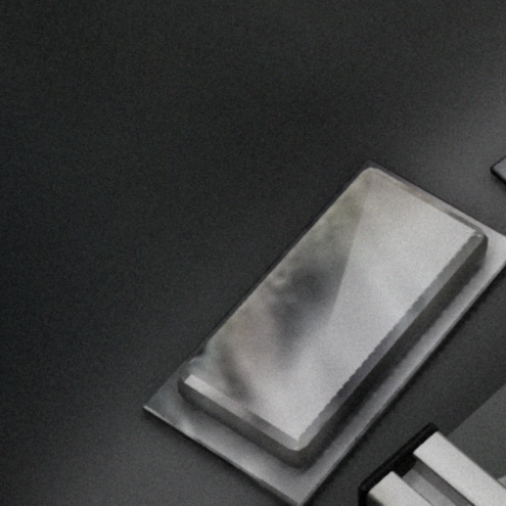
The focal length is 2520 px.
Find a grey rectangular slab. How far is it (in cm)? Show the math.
Position in the image: (377, 325)
Edge pixels: (220, 459), (440, 198)
Span in the image = √((440 - 220)² + (459 - 198)²) = 341 px
True span ≈ 10.9 cm
Depth = focal length · true span / span in the image = 2520 · 10.9 / 341 = 80.6 cm
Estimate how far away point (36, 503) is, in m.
0.74
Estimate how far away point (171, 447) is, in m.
0.75
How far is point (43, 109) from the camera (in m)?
0.83
